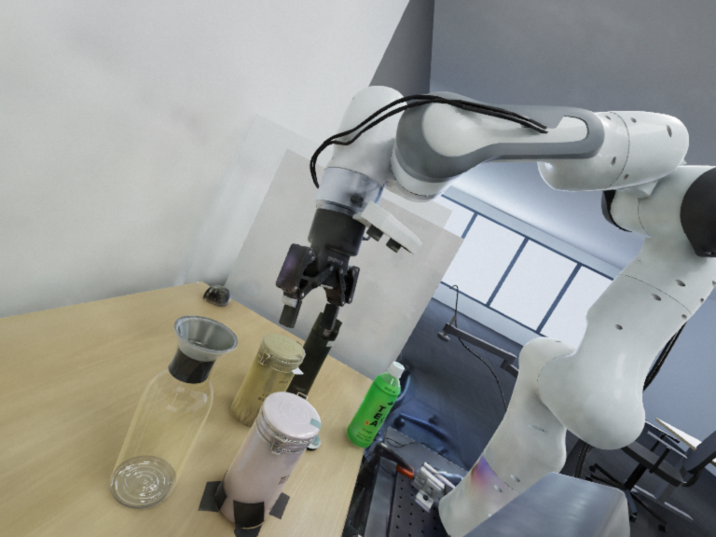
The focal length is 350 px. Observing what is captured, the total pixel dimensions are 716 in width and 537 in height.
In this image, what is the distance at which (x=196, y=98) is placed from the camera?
95.4 centimetres

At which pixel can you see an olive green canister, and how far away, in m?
[266, 375], 0.673 m

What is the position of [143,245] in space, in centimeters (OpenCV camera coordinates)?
(-64.3, -6.8, 104.5)

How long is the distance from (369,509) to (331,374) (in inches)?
16.97

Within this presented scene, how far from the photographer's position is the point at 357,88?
1.979 m

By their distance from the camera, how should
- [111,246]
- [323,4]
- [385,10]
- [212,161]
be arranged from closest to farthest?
[111,246], [212,161], [323,4], [385,10]

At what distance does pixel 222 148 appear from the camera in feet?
3.802

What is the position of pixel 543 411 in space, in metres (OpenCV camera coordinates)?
(0.327, 0.253, 0.617)

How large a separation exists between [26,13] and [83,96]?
152 millimetres

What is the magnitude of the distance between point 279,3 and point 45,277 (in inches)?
39.20

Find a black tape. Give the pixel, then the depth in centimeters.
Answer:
(206, 496), 52.2 centimeters

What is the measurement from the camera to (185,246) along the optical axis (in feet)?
4.054

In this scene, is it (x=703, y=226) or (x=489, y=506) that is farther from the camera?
(x=489, y=506)

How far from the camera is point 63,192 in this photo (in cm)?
75.0

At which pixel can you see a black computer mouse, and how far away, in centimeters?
[219, 296], 111.2 centimeters

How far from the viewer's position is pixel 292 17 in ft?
3.789

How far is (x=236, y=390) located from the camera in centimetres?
78.1

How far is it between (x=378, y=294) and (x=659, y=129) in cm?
81.5

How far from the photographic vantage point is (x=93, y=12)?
2.094ft

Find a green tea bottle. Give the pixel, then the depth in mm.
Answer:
(374, 407), 781 mm

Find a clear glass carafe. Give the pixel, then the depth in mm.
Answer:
(169, 418), 431 mm

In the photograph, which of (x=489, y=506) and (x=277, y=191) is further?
(x=277, y=191)

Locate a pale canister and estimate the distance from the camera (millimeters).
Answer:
(285, 425), 486 millimeters
